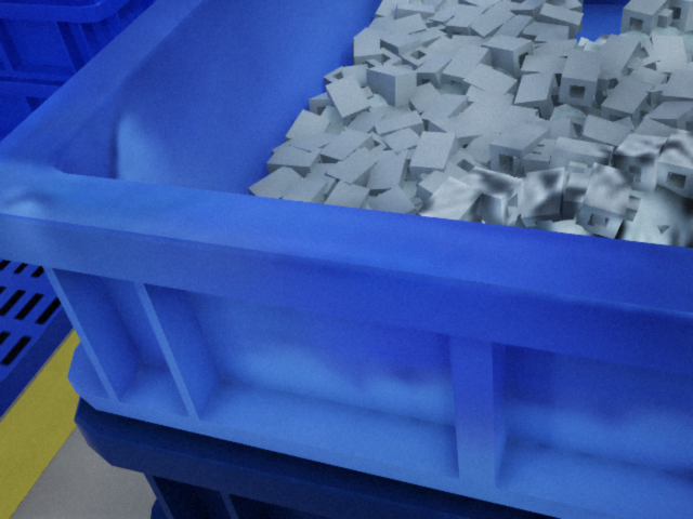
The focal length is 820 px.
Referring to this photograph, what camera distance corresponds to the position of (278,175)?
407mm

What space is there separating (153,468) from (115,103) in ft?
0.480

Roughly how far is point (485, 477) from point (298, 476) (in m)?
0.073

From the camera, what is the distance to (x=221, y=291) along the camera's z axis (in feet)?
0.802

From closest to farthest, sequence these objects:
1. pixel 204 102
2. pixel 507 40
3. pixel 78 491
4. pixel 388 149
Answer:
pixel 204 102 < pixel 388 149 < pixel 507 40 < pixel 78 491

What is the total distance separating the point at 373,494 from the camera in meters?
0.293

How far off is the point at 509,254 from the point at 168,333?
0.410 ft

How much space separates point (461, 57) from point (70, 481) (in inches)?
28.08

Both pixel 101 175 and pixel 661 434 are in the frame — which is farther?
pixel 101 175

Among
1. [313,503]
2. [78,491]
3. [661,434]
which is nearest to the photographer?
[661,434]

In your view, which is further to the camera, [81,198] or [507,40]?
[507,40]

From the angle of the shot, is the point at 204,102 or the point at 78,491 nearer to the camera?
the point at 204,102

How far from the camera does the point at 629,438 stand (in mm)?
261

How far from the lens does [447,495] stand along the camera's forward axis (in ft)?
0.946

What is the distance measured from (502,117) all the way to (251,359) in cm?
19.5

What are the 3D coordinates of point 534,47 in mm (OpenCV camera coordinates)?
(105, -119, 457)

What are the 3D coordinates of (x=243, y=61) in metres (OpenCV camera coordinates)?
(-0.050, -0.096, 0.397)

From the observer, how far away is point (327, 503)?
11.95 inches

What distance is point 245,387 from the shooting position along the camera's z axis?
0.316 m

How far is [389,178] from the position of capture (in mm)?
393

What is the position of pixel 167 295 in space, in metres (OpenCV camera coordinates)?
(-0.060, 0.012, 0.275)

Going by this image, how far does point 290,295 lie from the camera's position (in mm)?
234

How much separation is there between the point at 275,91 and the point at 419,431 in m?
0.215
